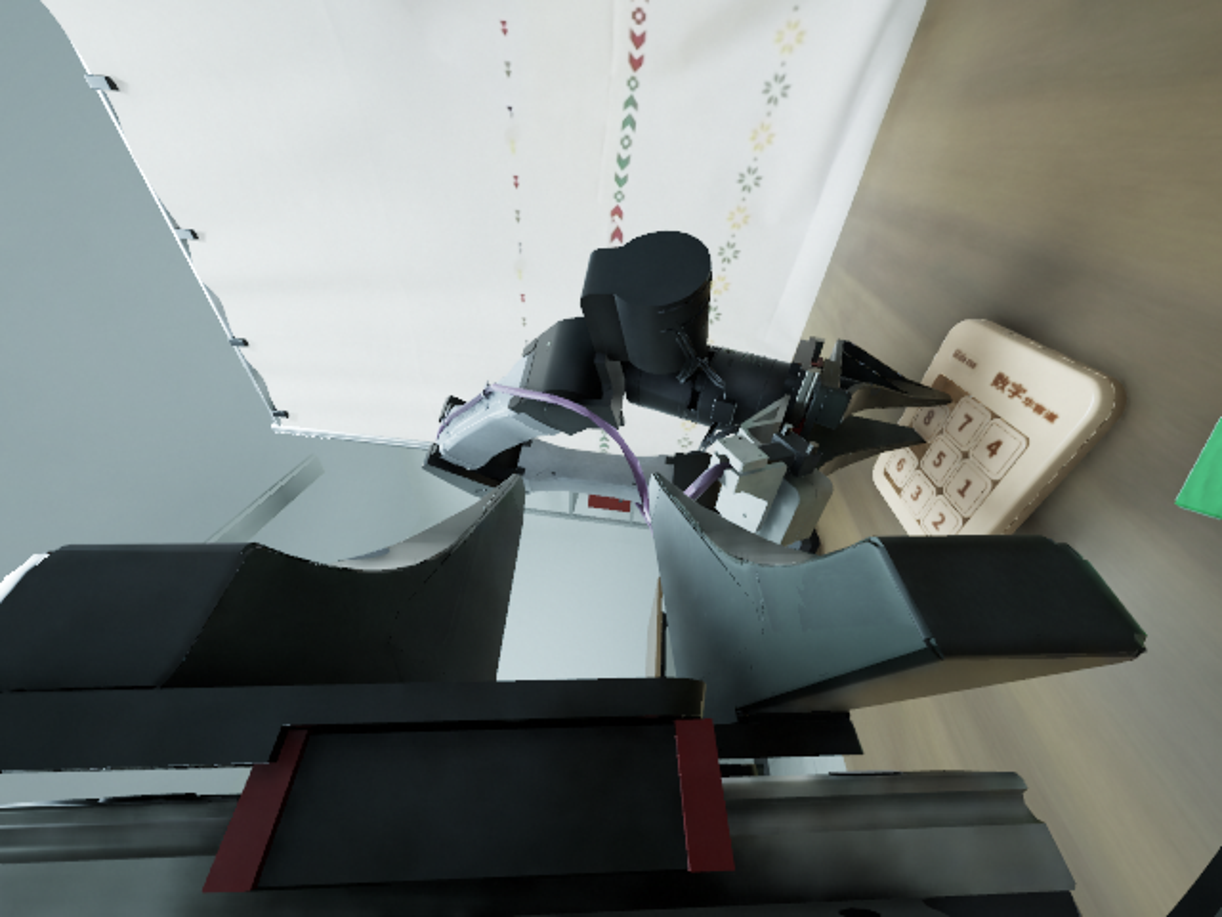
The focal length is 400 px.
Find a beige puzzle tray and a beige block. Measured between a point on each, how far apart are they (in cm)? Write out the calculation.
Beige puzzle tray: pixel (1003, 371), depth ≈ 22.2 cm
Beige block: pixel (967, 478), depth ≈ 23.8 cm
Difference in the image plane ≈ 6.1 cm
Depth difference = 23.8 - 22.2 = 1.6 cm
Total distance = sqrt(difference in the image plane^2 + depth difference^2) = sqrt(6.1^2 + 1.6^2) = 6.3 cm
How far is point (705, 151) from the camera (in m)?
0.473
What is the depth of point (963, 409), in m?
0.246
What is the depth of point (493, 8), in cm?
41.4
